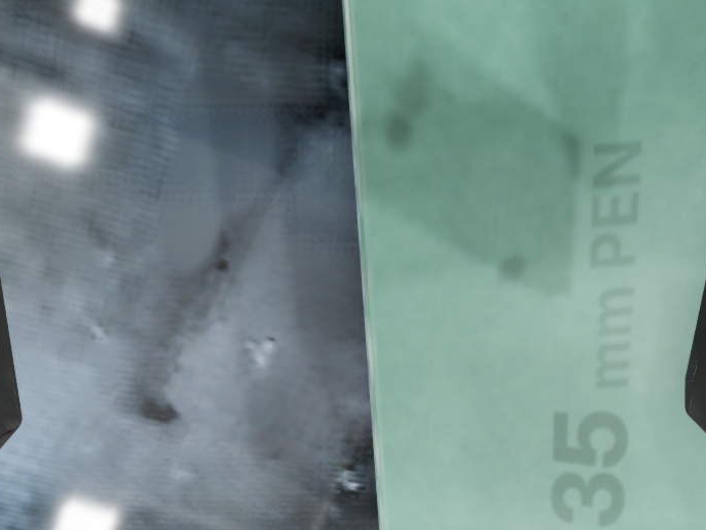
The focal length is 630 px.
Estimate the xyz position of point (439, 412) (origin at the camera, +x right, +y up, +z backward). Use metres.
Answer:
(0.015, -0.026, -0.110)

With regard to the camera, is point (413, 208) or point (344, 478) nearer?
point (413, 208)

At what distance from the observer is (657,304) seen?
0.105m

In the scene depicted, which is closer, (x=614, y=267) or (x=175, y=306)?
(x=614, y=267)

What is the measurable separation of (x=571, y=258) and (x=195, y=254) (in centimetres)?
9.3

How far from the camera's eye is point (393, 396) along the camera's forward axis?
109mm

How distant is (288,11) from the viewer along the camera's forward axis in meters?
0.141

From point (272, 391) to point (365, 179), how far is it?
8.7cm

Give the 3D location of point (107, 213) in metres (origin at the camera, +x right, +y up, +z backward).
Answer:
(-0.060, 0.013, -0.153)

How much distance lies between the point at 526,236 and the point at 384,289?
0.025 meters

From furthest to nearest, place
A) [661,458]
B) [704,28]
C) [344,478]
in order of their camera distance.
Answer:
[344,478], [661,458], [704,28]

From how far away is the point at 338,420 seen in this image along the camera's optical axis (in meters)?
0.170

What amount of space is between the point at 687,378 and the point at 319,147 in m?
0.095

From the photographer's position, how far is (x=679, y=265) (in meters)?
0.103

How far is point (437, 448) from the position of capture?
0.112m

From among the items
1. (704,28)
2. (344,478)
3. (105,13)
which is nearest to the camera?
(704,28)

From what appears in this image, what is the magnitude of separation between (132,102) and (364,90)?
0.245ft

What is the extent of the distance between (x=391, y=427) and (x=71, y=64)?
10.8 centimetres

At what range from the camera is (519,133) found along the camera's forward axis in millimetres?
97

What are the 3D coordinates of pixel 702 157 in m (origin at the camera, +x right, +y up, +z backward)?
(0.055, 0.017, -0.098)

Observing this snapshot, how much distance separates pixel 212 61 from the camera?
0.472 feet

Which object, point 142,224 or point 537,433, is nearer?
point 537,433

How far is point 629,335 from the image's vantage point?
0.349 ft
